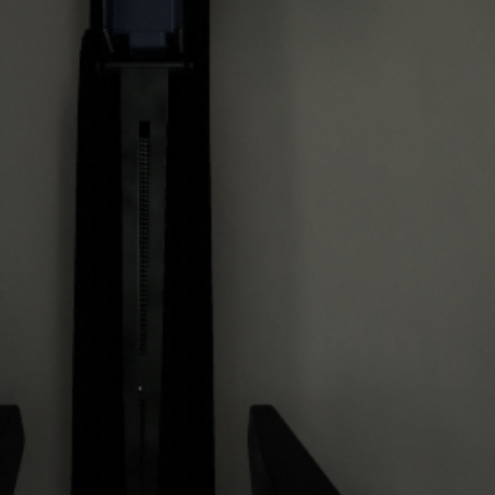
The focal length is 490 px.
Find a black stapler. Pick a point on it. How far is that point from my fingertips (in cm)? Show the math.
Where the fingertips would meet: at (136, 425), depth ~ 9.3 cm
Black stapler: at (140, 403), depth ~ 9.3 cm
Ahead = object depth - fingertip depth = 9.3 - 9.3 = 0.0 cm
Right of the fingertips ~ 0.1 cm
Down from the fingertips ~ -0.4 cm
Total distance = sqrt(ahead**2 + right**2 + down**2) = sqrt(0.0**2 + 0.1**2 + (-0.4)**2) = 0.4 cm
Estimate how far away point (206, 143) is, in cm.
9.9
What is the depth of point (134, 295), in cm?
9.6
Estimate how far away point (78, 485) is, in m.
0.095
